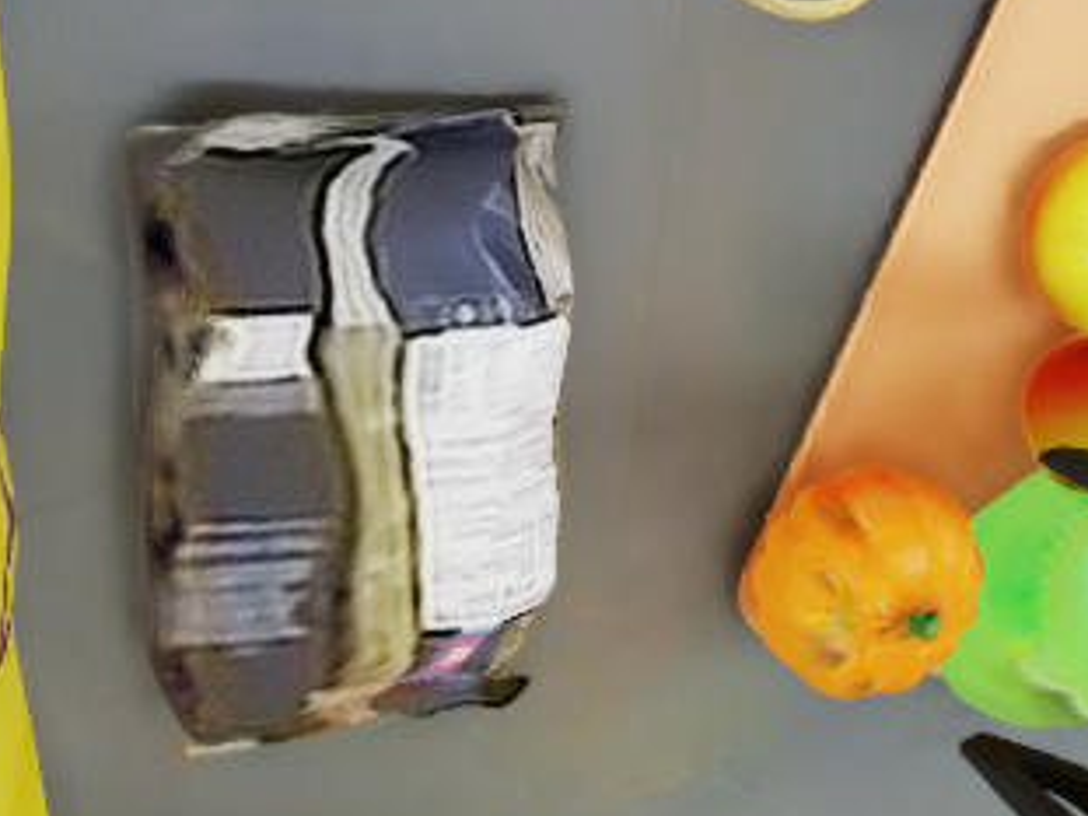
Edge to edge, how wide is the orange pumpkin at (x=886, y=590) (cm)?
7.9 cm

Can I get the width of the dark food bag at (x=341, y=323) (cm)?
12.8 cm

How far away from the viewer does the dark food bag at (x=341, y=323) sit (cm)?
54.9 cm

